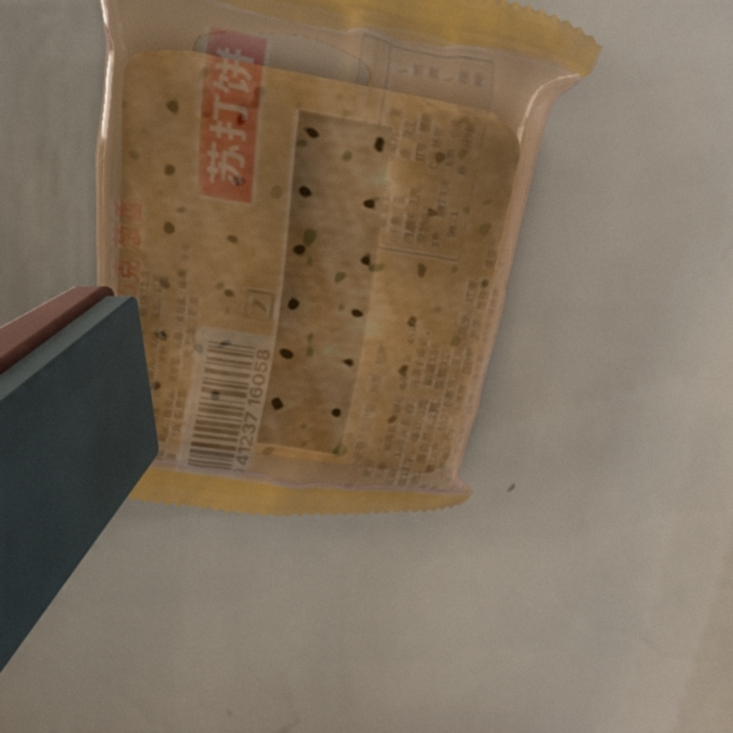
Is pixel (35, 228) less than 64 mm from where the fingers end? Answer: No
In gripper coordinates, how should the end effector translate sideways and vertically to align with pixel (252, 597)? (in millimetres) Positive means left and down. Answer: [+48, +79]
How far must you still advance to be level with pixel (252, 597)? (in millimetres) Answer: 57
